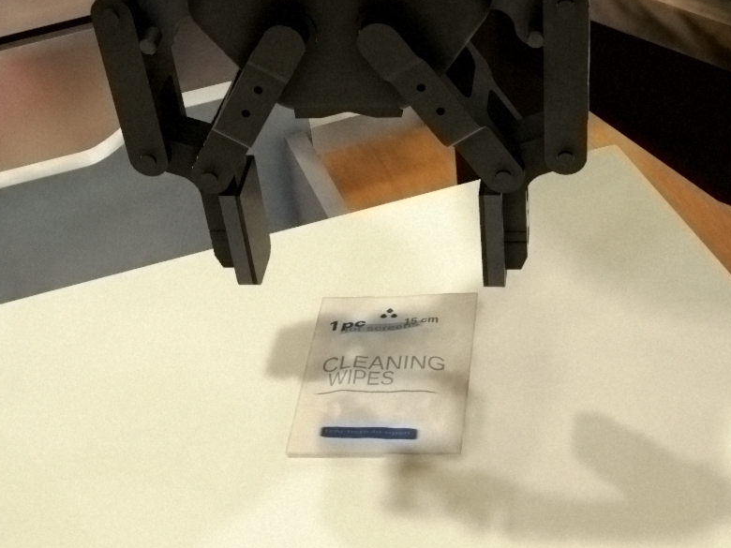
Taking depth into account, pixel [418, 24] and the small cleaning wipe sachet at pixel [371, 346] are 14.1 cm apart.
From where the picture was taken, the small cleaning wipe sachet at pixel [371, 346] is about 48.6 cm away.
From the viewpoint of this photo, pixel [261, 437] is 45.9 cm away.
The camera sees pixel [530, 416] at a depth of 45.5 cm.
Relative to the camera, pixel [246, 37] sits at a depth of 39.0 cm.
